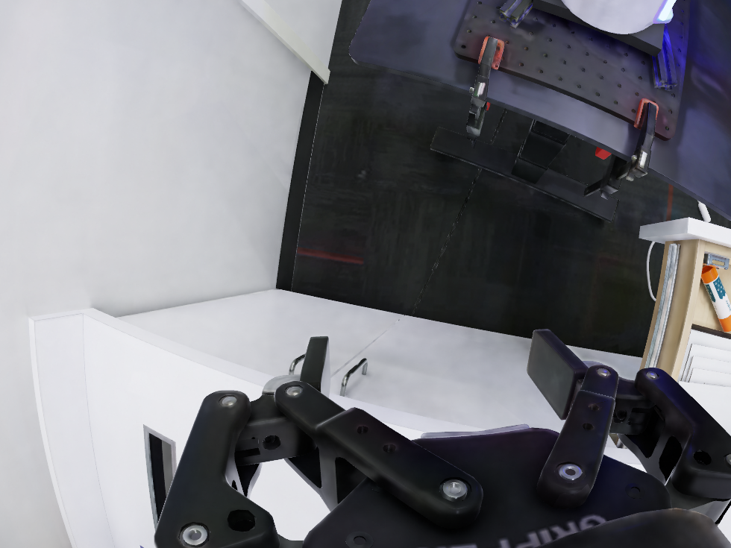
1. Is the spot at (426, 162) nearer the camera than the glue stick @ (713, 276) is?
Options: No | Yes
No
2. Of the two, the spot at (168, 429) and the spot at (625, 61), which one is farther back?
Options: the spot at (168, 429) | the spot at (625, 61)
the spot at (168, 429)
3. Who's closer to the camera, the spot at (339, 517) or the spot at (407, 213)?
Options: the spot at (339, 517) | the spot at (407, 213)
the spot at (339, 517)
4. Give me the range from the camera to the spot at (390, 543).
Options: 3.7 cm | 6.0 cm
6.0 cm
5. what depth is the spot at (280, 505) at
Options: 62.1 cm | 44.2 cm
44.2 cm
